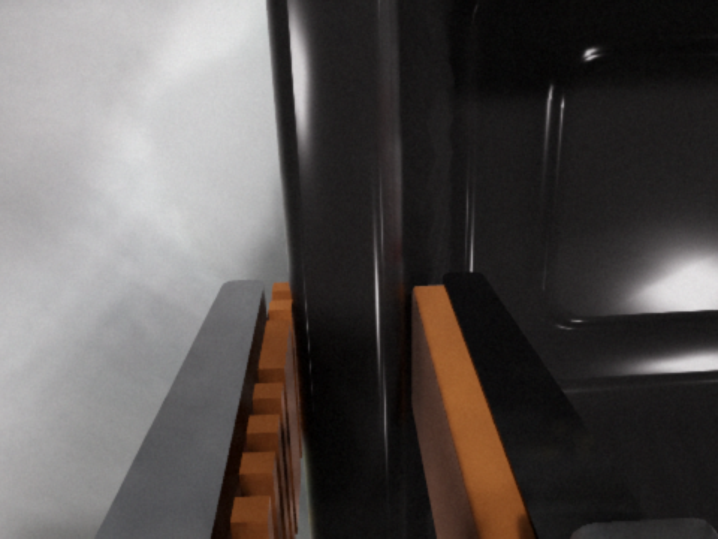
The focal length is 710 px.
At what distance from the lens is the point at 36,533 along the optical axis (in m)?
0.250

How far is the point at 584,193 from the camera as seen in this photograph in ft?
0.382

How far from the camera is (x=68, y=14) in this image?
18.4cm

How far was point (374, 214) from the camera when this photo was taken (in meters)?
0.060

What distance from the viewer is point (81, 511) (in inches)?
9.73

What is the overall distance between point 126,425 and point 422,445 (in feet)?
0.628

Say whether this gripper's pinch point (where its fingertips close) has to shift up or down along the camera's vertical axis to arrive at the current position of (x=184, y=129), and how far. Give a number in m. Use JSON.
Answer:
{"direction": "up", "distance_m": 0.047}

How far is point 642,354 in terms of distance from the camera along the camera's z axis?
0.131 m

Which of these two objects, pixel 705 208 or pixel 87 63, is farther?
pixel 87 63

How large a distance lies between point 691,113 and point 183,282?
150mm

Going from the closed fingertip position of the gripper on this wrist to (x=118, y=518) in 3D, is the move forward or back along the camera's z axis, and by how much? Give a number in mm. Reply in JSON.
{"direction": "back", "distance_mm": 32}

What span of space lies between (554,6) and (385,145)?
2.49 inches

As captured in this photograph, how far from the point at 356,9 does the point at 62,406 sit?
212 mm

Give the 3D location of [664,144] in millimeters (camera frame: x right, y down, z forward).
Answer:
(49, -20, 114)

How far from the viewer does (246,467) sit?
1.67 inches

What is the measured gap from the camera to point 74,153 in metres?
0.199

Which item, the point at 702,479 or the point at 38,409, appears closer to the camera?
the point at 702,479

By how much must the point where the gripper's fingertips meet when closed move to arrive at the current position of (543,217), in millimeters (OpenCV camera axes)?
(31, -17, 47)

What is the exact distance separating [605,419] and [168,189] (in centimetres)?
13.4

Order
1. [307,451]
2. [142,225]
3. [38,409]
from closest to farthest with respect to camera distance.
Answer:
[307,451] < [142,225] < [38,409]

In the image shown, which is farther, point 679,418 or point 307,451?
point 679,418

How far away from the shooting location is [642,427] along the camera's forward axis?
128 mm

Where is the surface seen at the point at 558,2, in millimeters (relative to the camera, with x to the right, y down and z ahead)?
(30, -40, 107)

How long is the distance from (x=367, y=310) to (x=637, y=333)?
0.275 ft

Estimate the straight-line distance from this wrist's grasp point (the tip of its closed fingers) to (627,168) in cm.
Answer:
6.6

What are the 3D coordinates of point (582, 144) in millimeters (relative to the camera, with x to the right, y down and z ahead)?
(36, -20, 113)

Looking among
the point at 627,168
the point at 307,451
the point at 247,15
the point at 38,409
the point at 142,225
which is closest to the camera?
the point at 307,451
